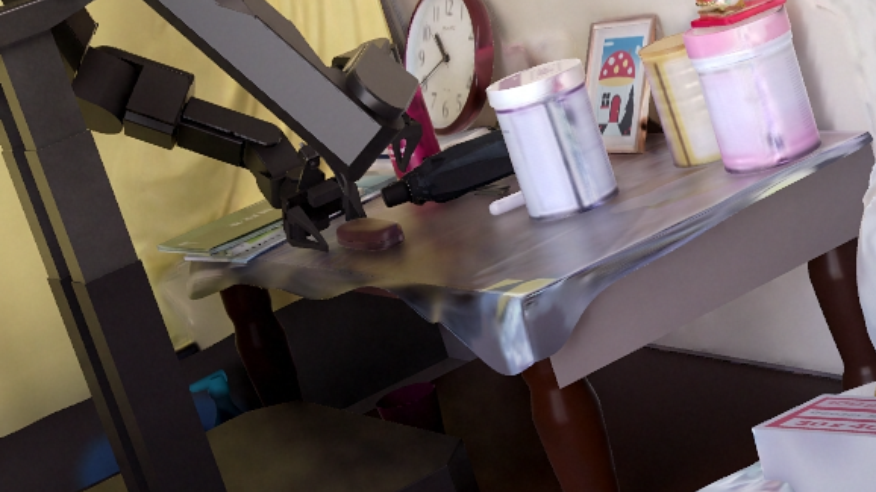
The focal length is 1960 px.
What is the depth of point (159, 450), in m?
2.499
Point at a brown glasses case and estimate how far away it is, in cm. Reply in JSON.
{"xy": [353, 230], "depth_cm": 277.4}
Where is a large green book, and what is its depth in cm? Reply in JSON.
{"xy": [220, 238], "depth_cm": 298.9}
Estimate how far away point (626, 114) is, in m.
2.835
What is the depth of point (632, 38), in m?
2.851
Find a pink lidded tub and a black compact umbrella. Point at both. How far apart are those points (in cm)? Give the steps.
Pink lidded tub: pixel (760, 108), depth ~ 245.9 cm
Black compact umbrella: pixel (459, 161), depth ~ 288.8 cm
Offset in the image plane ~ 38.6 cm
Depth offset = 288.8 - 245.9 = 42.9 cm
Total distance = sqrt(offset in the image plane**2 + depth offset**2) = sqrt(38.6**2 + 42.9**2) = 57.7 cm
